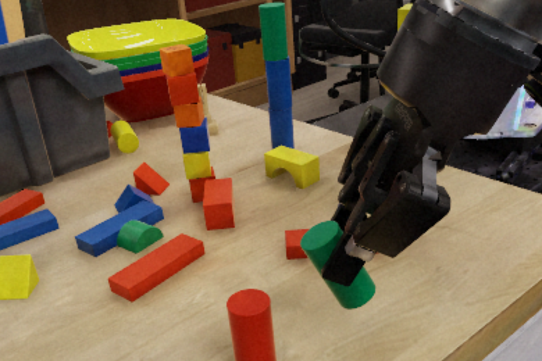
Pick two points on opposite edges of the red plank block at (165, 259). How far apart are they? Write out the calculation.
Physical span ≈ 9.2 cm
Edge pixels: (115, 293), (197, 239)
Span in pixels = √((197 - 115)² + (293 - 239)²) = 98 px
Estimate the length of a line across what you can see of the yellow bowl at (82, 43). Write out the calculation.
Physical span ≈ 21.3 cm
Edge pixels: (72, 48), (202, 28)
Span in pixels = √((202 - 72)² + (48 - 28)²) = 132 px
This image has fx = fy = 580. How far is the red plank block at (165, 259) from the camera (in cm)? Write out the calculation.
Distance = focal length × physical span / span in pixels = 580 × 9.2 / 98 = 54.4 cm
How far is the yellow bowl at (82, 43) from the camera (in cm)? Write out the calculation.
Distance = focal length × physical span / span in pixels = 580 × 21.3 / 132 = 93.6 cm
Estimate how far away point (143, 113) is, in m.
0.89
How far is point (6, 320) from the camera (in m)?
0.49
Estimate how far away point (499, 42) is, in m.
0.29
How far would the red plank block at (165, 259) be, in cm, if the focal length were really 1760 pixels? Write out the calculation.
Distance = focal length × physical span / span in pixels = 1760 × 9.2 / 98 = 165.2 cm
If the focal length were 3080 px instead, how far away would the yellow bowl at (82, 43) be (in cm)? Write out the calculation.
Distance = focal length × physical span / span in pixels = 3080 × 21.3 / 132 = 497.0 cm
